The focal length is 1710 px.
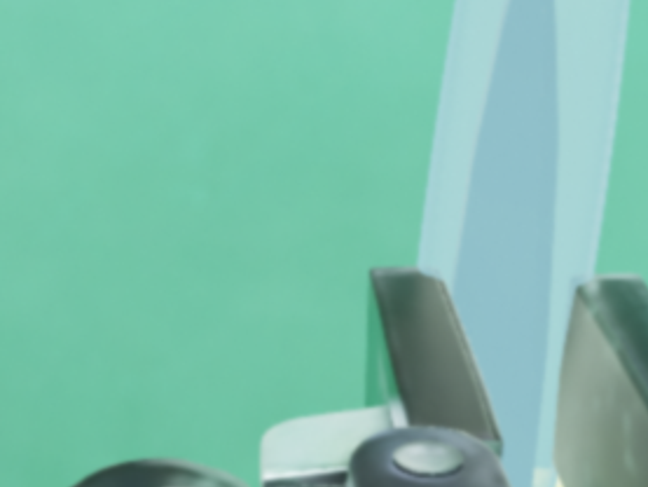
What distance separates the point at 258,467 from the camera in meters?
0.305

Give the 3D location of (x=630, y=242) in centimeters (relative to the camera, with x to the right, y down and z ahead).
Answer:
(5.9, 0.0, 33.2)

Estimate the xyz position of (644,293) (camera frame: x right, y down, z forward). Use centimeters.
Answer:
(3.0, 0.5, 16.2)

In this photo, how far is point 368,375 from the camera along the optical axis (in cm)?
16.6

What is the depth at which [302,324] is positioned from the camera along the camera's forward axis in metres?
0.320

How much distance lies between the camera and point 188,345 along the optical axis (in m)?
0.315

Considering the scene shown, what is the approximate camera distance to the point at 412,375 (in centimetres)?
14.2

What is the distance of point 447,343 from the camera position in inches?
5.83

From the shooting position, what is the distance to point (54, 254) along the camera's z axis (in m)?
0.322

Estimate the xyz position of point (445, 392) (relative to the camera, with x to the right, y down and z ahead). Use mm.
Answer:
(10, 12, 139)

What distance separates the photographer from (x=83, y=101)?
13.35 inches

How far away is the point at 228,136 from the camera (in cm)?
33.9
